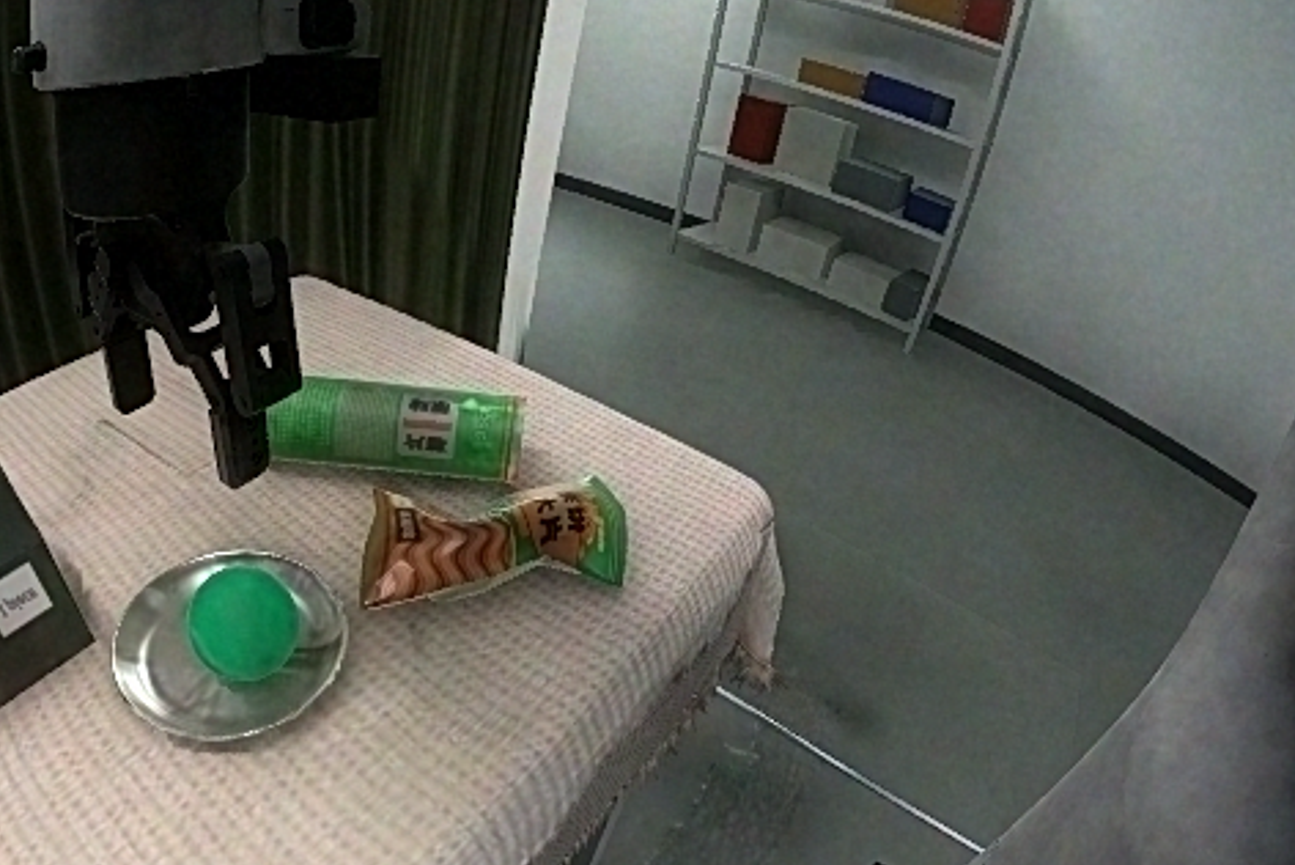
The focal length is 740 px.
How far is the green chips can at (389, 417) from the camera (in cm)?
52.2
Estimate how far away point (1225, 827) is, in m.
0.105
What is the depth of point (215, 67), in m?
0.186
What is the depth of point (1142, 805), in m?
0.124
